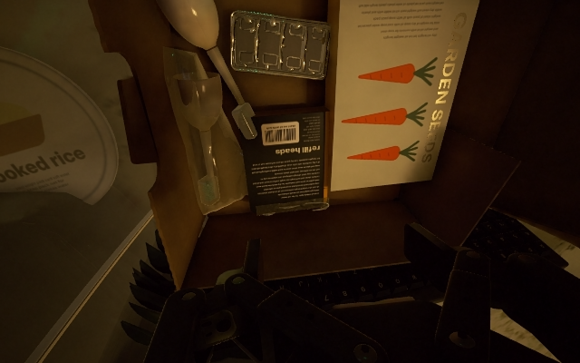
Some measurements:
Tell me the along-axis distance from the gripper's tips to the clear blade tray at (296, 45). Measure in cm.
7.9 centimetres along the approach axis.
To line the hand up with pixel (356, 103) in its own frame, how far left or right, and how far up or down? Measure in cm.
The in-plane displacement from the gripper axis to pixel (356, 103) amounts to 3.8 centimetres to the right and 8.7 centimetres up.
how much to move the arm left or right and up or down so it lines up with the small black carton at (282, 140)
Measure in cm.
That's 2.5 centimetres to the left and 5.4 centimetres up.
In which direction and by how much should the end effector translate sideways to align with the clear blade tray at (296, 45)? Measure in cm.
For the clear blade tray at (296, 45): 1.3 centimetres to the left.
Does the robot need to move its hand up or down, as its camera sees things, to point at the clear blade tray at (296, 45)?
In the picture, up.
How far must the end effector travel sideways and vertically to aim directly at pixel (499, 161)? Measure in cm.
Go 15.1 centimetres to the right and 3.9 centimetres up.
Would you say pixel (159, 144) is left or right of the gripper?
Left!
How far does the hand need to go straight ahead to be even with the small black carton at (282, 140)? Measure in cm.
Something like 9.1 centimetres.
